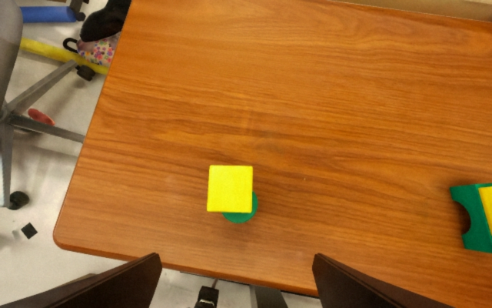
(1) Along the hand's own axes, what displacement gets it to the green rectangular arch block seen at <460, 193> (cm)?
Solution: It's 21.4 centimeters to the right, 4.7 centimeters down and 10.6 centimeters forward in the gripper's frame.
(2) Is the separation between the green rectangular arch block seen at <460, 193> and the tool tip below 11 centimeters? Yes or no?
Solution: no
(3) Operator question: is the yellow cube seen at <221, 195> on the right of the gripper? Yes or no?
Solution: no
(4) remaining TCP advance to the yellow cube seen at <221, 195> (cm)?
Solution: It's 4.5 centimeters.
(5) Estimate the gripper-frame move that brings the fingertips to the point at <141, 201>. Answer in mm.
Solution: In the end effector's own frame, reaching the point at <141, 201> takes a move of 103 millimeters to the left, 60 millimeters down and 110 millimeters forward.
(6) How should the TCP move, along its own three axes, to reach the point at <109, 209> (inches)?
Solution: The TCP reaches the point at <109, 209> after a tool-frame translation of 5.3 inches to the left, 2.6 inches down and 4.1 inches forward.
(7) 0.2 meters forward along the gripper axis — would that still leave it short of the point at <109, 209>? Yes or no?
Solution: no
